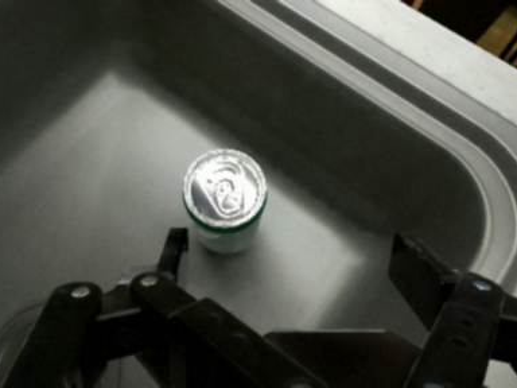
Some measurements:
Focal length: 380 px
To center the surface at <426, 147> on the tool axis, the gripper moves ten centimetres to the right and two centimetres up.
Measured left/right from the fingertips, the drink can @ <218, 190> sits three centimetres to the left.
Moving straight along its axis, the tool tip reaches the level of the drink can @ <218, 190> after eight centimetres.
Expressed in the hand's own frame, the displacement to the surface at <140, 16> is ten centimetres to the left, eleven centimetres up and twenty-three centimetres forward.
Distance from the claw tips to the surface at <248, 217> is estimated at seven centimetres.
Along where the gripper points, the separation between its tips and the surface at <426, 147> is eight centimetres.
